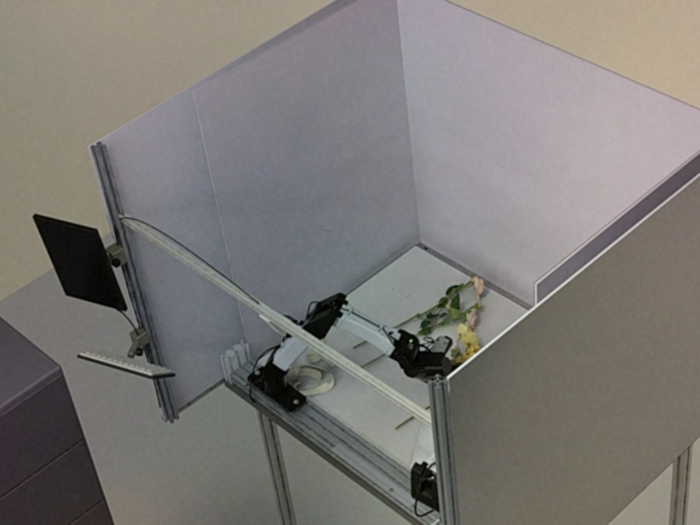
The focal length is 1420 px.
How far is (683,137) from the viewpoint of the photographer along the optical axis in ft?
11.563

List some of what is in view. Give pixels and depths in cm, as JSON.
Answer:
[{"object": "keyboard", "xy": [147, 368], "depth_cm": 383.9}, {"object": "pale pink flowers", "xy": [455, 301], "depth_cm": 438.0}, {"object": "single pale pink rose", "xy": [476, 283], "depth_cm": 441.6}]

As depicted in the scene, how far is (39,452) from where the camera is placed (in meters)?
4.265

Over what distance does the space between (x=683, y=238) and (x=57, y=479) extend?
2.105 meters

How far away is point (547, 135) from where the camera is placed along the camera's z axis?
3915 mm

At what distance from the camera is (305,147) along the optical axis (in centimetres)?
410.9

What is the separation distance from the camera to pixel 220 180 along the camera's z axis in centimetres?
393.2

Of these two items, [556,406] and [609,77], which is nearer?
[556,406]

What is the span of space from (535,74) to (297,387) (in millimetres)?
1178

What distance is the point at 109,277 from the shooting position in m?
3.724

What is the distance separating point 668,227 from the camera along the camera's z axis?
3.255 metres

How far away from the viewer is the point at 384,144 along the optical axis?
4.347 m

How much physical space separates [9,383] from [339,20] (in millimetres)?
1426

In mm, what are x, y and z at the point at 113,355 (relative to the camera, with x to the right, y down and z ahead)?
(-656, 257, 3934)

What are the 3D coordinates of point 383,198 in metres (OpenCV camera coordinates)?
(0.104, -0.201, 4.460)

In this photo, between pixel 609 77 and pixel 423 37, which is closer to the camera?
pixel 609 77

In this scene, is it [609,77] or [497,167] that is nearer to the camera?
[609,77]

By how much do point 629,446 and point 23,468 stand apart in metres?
1.804
